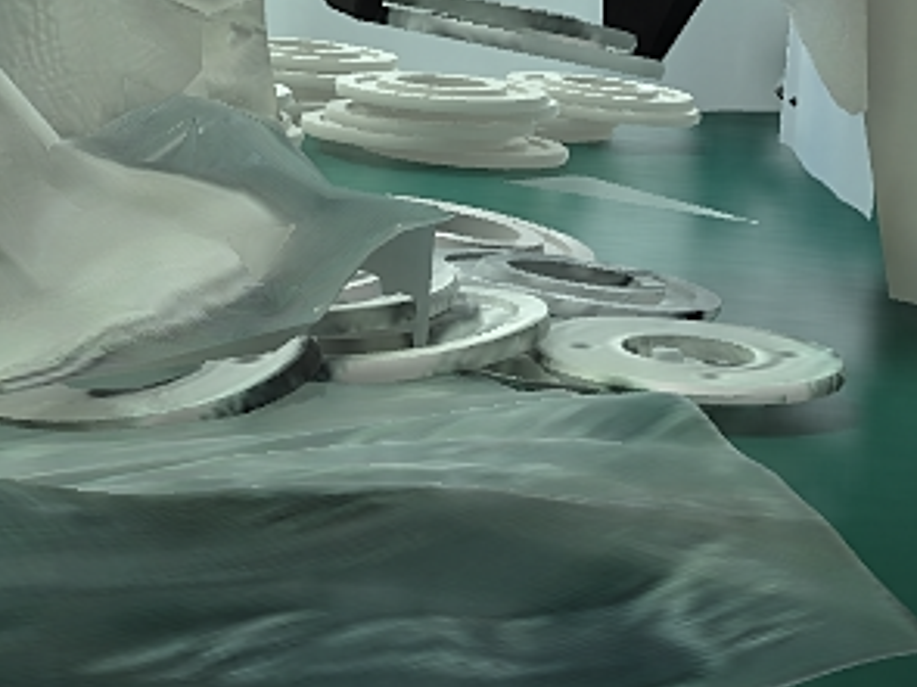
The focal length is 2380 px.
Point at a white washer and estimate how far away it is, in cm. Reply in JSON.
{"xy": [418, 122], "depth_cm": 53.4}
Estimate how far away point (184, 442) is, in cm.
26.4
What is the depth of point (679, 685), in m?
0.156
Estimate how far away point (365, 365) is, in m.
0.311
